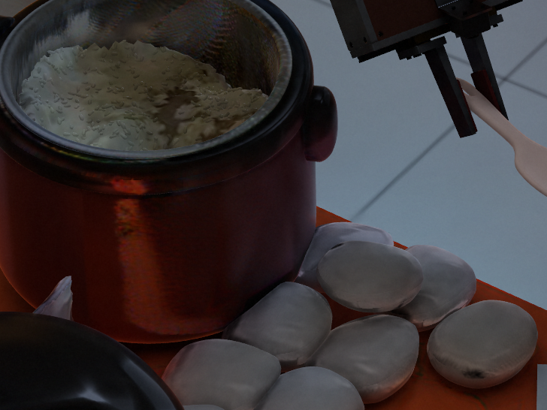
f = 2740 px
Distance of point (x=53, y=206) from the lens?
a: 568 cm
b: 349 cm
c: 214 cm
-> c
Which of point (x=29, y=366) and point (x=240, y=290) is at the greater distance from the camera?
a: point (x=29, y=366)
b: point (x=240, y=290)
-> b
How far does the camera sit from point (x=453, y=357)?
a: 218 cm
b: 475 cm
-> a
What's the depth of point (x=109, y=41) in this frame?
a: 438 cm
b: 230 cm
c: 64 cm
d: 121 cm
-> b
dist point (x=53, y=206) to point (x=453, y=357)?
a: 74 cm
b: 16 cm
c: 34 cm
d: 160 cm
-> c
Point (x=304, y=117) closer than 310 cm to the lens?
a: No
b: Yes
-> b
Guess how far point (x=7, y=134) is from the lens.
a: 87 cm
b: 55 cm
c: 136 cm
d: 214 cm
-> d
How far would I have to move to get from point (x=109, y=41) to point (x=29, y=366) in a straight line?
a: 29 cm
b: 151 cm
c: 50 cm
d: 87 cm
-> c
